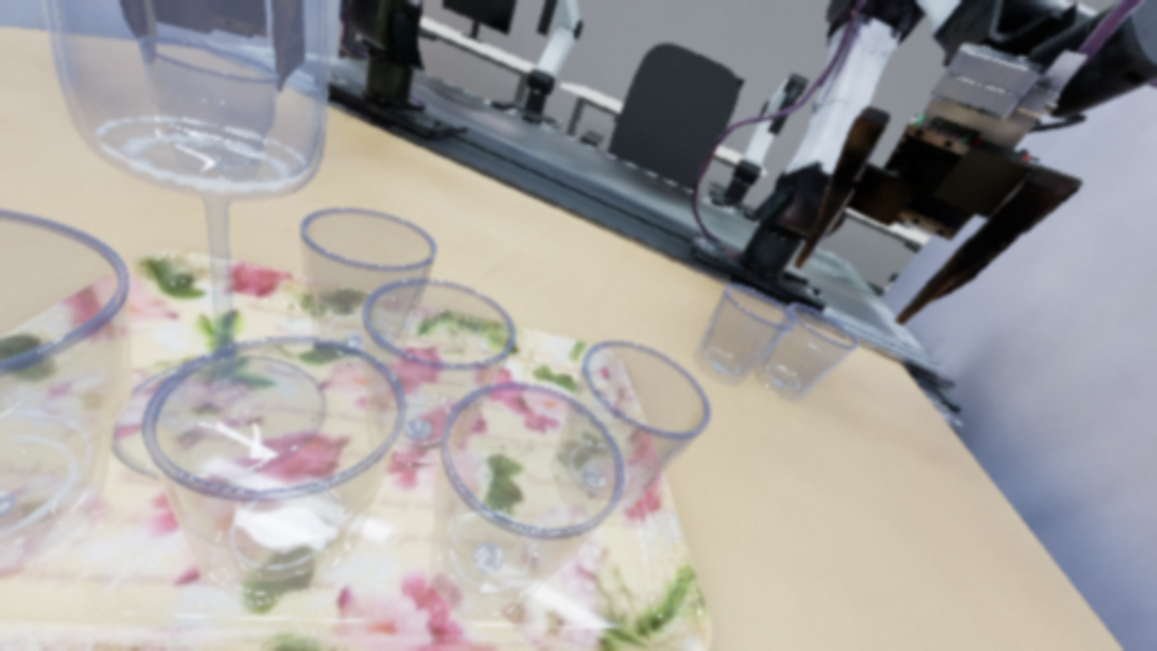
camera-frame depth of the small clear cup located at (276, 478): 17.2 centimetres
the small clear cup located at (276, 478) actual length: 8.3 centimetres
